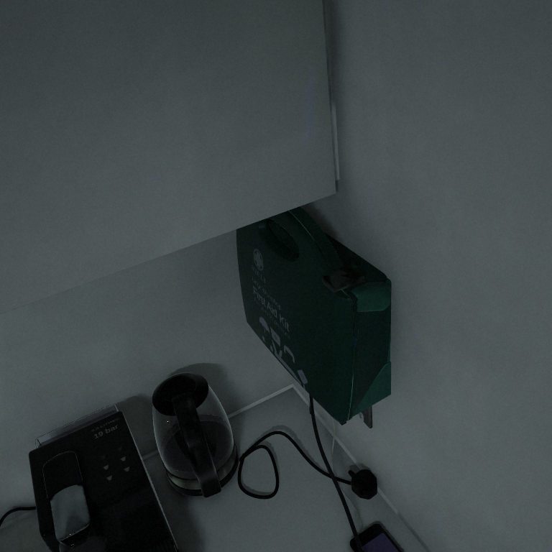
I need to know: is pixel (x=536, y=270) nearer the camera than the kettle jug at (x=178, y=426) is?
yes

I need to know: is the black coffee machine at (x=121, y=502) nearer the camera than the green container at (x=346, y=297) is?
no

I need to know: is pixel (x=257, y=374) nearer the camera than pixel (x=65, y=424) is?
no

